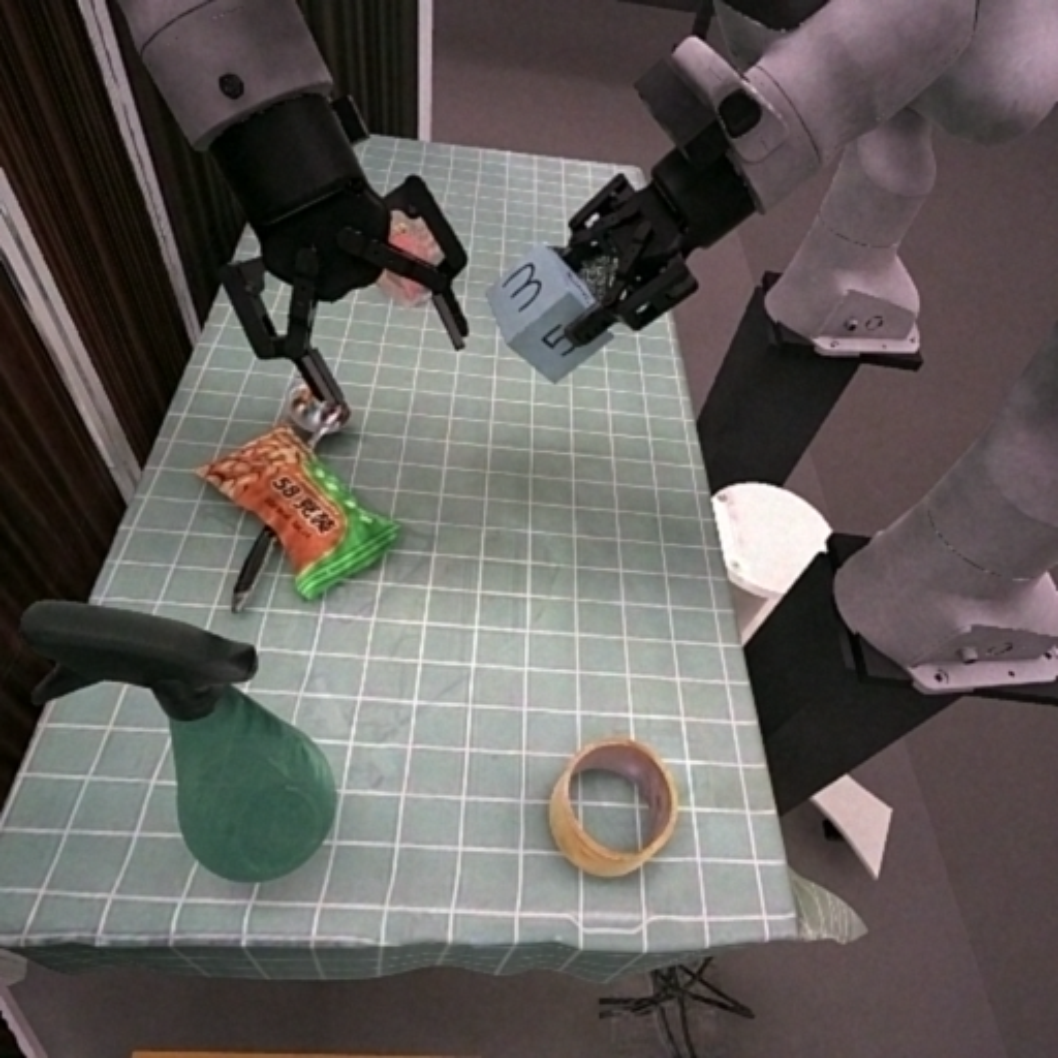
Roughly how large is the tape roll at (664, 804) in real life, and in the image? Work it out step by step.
True size ≈ 10.3 cm
Opposite edges: (564, 854), (659, 758)
Size in pixels = √((659 − 564)² + (854 − 758)²) = 135 px
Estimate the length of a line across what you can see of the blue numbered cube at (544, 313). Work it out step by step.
True size ≈ 9.5 cm
Opposite edges: (508, 272), (585, 359)
Size in pixels = √((585 − 508)² + (359 − 272)²) = 116 px
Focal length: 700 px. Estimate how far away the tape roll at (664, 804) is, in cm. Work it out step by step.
Depth = focal length × true size / size in pixels = 700 × 10.3 / 135 = 53.4 cm
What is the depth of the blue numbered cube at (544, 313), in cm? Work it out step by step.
Depth = focal length × true size / size in pixels = 700 × 9.5 / 116 = 57.3 cm
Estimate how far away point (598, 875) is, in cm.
53.9
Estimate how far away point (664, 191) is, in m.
0.514
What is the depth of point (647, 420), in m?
0.856
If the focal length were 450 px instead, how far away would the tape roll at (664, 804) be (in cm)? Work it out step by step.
Depth = focal length × true size / size in pixels = 450 × 10.3 / 135 = 34.3 cm
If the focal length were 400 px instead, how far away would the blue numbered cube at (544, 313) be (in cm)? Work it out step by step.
Depth = focal length × true size / size in pixels = 400 × 9.5 / 116 = 32.8 cm
